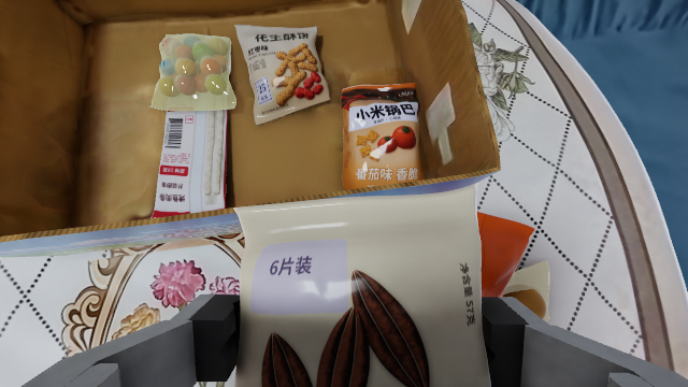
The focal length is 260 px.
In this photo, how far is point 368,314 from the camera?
68mm

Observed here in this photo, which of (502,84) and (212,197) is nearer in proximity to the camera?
(212,197)

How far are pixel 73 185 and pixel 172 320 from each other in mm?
271

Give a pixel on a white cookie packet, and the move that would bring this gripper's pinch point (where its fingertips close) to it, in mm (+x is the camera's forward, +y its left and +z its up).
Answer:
[294, 52], offset (164, 51, 176)

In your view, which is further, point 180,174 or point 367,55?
point 367,55

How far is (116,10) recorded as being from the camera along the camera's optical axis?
27.7cm

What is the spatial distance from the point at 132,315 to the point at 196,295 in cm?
5.8

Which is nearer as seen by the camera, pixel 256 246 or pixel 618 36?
pixel 256 246

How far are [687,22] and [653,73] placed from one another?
0.596 feet

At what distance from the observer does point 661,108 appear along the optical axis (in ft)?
2.159

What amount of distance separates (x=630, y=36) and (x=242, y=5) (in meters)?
0.996

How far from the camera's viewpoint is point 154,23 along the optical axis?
0.934 ft

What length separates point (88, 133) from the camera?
0.834 ft

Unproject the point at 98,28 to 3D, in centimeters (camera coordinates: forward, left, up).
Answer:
(28.1, 26.3, 17.7)

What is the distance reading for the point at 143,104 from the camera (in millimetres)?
263

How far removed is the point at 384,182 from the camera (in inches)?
9.11

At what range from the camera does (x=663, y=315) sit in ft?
0.764

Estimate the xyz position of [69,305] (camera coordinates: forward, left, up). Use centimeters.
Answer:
(23.7, 24.7, -10.1)
